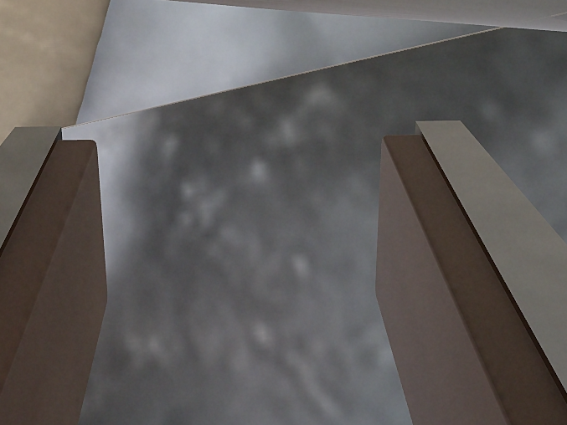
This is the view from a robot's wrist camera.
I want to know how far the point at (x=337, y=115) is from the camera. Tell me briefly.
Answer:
18.8cm.
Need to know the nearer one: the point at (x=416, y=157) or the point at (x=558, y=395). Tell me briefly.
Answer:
Going with the point at (x=558, y=395).
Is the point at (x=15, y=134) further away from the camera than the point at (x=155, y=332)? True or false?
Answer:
False.
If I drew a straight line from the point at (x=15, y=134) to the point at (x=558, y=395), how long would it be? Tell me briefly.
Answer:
Estimated: 4.9cm.
